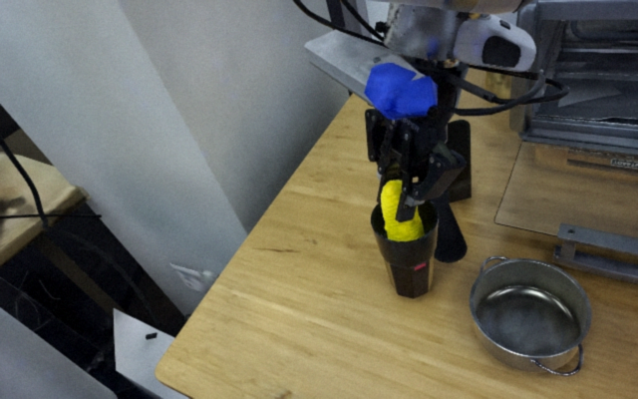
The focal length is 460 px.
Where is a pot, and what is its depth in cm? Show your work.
Pixel: (544, 310)
Endpoints: (517, 369), (540, 260)
Apparent size = sqrt((540 - 517)**2 + (369 - 260)**2) = 111 px
Real size ~ 12.6 cm
Distance = focal length * real size / apparent size = 460 * 12.6 / 111 = 52.2 cm
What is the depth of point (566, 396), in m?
0.483
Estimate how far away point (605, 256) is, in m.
0.577
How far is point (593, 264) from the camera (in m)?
0.557
